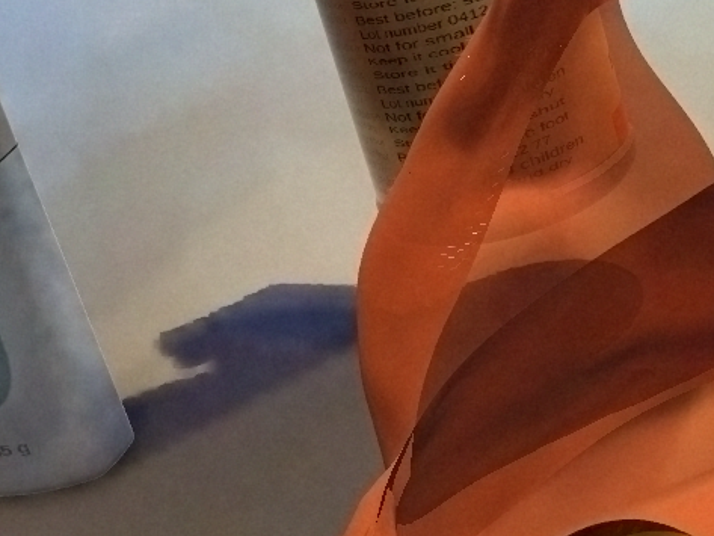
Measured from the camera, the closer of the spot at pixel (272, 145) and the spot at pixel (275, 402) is the spot at pixel (275, 402).
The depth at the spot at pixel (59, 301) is 498 mm.
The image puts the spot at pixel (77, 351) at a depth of 502 mm.
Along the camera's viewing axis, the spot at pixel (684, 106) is 594 mm out.
